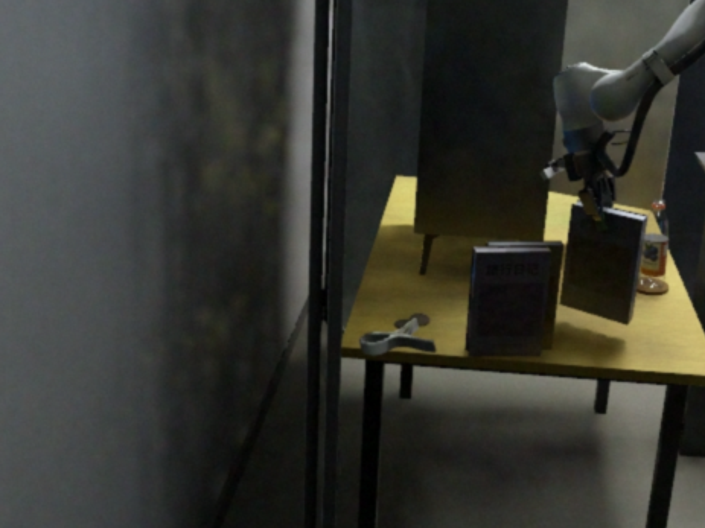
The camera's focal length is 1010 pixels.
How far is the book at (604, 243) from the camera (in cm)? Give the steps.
Real size ≈ 25.0 cm
Endpoints: (593, 314), (610, 206)
Size in pixels = √((610 - 593)² + (314 - 206)²) = 109 px
Depth = focal length × real size / size in pixels = 1010 × 25.0 / 109 = 231.7 cm
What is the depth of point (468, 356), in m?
2.110
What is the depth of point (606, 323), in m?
2.317
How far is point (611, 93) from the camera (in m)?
2.006
